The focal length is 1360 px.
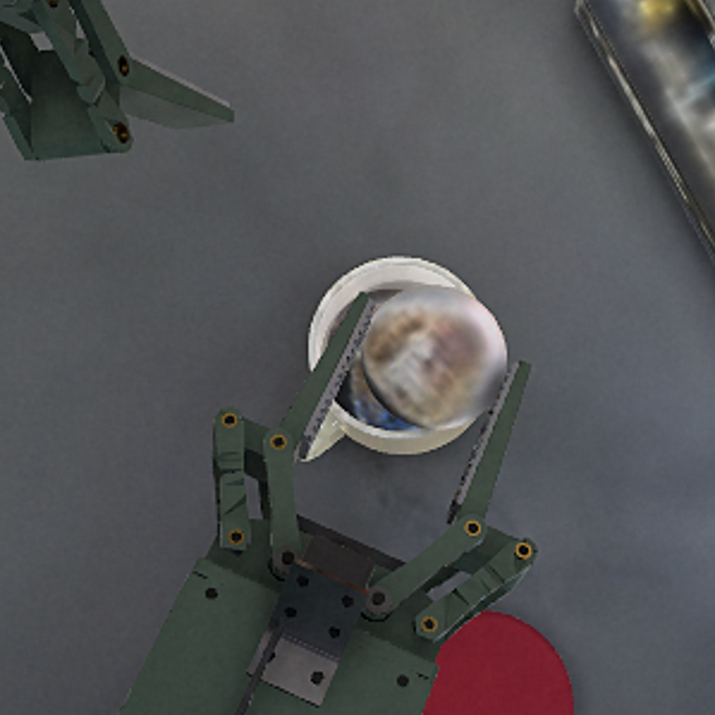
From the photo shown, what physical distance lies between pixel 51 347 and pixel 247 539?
0.244 metres

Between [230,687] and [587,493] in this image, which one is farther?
[587,493]

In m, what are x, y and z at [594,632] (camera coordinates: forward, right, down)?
(0.664, 0.115, 0.133)

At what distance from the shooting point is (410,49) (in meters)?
0.693

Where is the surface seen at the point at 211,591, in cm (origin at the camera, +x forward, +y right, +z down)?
(47.1, -5.0, 8.1)

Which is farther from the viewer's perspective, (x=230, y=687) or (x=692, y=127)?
(x=692, y=127)

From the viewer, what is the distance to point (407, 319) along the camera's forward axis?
0.556 m

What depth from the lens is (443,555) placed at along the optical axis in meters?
0.493

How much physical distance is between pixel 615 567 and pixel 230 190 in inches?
10.54

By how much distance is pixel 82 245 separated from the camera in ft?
2.272

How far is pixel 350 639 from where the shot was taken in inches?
18.50

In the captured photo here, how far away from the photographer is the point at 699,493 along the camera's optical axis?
0.667m

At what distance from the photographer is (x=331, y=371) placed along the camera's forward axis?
1.729 ft

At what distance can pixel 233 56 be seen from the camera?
69.7 cm

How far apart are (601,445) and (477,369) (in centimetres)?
14.2

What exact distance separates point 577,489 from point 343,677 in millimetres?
239

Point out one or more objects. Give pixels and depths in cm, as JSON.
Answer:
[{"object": "badge", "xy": [431, 340], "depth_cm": 55.5}]
